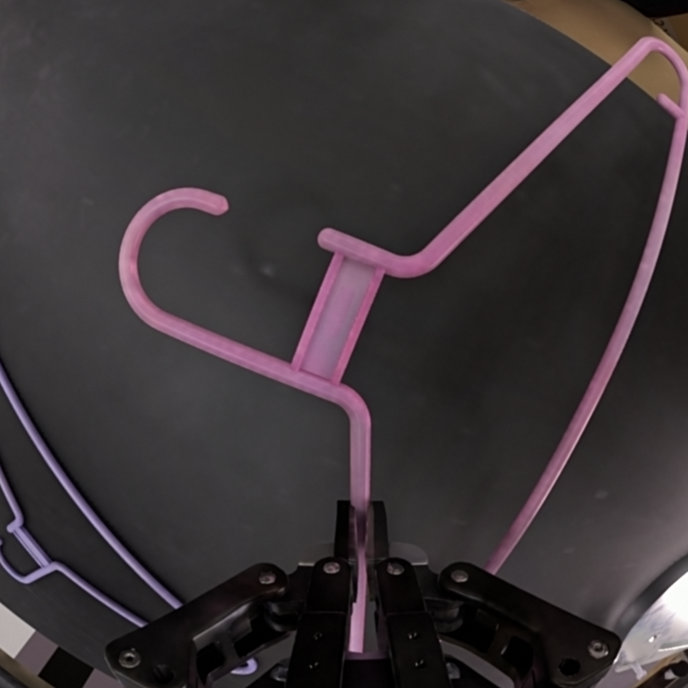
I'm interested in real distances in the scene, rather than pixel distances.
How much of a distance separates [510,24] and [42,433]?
0.40 meters

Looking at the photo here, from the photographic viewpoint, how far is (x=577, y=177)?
0.567 feet

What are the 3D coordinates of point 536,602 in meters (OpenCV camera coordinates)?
(0.052, 0.072, 0.081)

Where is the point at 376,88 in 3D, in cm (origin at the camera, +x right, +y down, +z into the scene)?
(1.6, -13.1, 16.8)

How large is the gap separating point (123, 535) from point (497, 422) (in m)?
0.26

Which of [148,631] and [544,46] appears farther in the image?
[544,46]

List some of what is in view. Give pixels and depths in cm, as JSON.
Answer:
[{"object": "purple clothes hanger", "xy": [45, 563], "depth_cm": 23.1}, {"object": "pink clothes hanger", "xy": [352, 284], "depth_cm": 12.8}, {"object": "metal plate", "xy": [675, 600], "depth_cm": 21.0}]

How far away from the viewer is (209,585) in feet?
0.74

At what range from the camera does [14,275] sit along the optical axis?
19.0 cm

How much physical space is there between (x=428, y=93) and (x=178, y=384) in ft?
0.67

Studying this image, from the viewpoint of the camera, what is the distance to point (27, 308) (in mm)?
194

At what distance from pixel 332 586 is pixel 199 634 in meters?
0.04

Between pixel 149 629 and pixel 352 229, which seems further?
pixel 352 229

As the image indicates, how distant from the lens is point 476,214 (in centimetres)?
12.1

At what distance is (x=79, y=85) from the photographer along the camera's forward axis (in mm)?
167

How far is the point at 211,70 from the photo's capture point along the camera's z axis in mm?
167

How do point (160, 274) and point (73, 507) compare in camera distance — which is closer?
point (160, 274)

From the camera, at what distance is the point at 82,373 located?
0.656 ft
